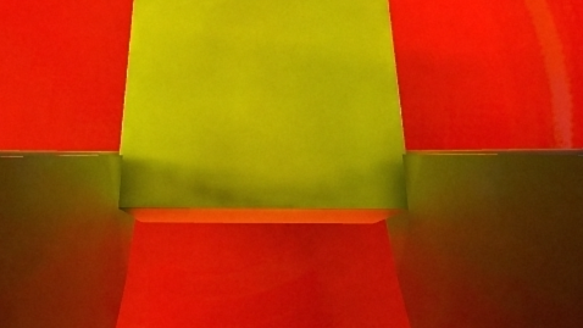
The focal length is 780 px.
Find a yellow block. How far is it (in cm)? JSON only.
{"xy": [223, 84], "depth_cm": 11.4}
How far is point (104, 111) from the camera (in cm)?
17.8
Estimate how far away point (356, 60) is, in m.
0.117
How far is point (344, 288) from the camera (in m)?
0.168
